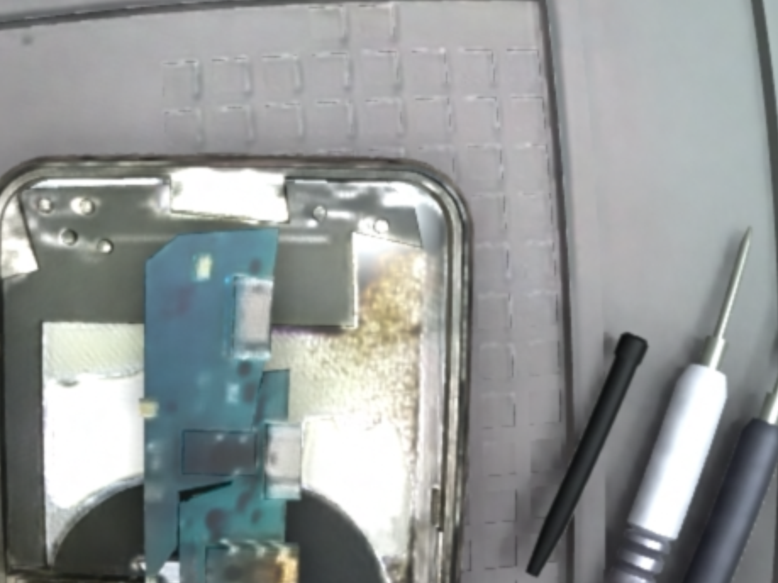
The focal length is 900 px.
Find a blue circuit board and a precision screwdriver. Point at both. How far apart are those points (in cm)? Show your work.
Blue circuit board: pixel (221, 277), depth ≈ 12.3 cm
Precision screwdriver: pixel (758, 463), depth ≈ 12.3 cm
Difference in the image plane ≈ 8.5 cm
Depth difference = 12.3 - 12.3 = 0.0 cm
Straight-line distance = √(difference in the image plane² + depth difference²) = √(8.5² + 0.0²) = 8.5 cm
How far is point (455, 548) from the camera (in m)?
0.12
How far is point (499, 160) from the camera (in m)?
0.13
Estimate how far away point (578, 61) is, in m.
0.12
